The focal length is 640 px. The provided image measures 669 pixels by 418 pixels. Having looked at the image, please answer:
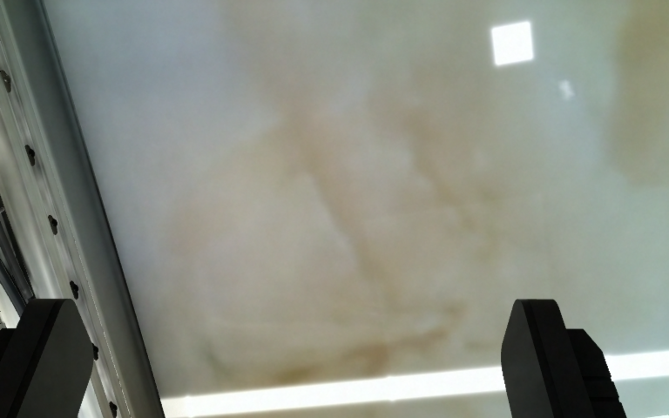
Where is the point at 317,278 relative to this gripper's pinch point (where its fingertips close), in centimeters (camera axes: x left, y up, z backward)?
(0.3, -2.4, -27.4)

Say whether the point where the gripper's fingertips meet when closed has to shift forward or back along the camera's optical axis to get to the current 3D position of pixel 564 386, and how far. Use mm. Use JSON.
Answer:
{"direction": "back", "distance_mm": 27}

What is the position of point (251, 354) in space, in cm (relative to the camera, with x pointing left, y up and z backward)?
(5.5, -9.7, -42.8)

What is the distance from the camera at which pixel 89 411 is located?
371mm

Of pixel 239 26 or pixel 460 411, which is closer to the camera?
pixel 239 26

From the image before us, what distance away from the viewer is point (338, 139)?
0.381m

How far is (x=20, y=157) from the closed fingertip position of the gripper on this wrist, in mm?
254

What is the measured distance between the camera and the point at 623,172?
1.226ft

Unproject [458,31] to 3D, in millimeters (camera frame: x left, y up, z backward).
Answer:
(-69, 98, -357)

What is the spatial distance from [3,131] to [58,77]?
2.67 inches

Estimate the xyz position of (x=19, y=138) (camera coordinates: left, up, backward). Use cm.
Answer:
(16.3, 3.6, -33.3)

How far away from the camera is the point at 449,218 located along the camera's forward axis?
39.0cm

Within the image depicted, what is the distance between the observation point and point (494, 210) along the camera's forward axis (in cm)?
38.6

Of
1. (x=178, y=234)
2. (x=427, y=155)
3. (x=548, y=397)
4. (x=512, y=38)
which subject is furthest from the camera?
(x=178, y=234)

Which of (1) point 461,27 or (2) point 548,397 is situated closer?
(2) point 548,397

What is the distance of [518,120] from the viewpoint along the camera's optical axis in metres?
0.369

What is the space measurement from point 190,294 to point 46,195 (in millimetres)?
111

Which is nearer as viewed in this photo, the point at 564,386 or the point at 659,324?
the point at 564,386

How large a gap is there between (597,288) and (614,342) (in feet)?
0.130

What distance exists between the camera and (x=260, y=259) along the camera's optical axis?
0.407 metres

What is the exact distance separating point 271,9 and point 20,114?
146mm

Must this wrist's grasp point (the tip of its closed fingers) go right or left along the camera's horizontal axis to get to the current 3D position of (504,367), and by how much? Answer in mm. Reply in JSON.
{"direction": "right", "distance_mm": 43}

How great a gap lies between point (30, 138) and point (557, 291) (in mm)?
318

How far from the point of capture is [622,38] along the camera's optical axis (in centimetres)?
35.2

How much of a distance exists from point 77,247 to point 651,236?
0.337 m

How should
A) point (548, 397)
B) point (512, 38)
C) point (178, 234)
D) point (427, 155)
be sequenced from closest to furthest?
point (548, 397), point (512, 38), point (427, 155), point (178, 234)

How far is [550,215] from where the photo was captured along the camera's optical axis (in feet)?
1.261
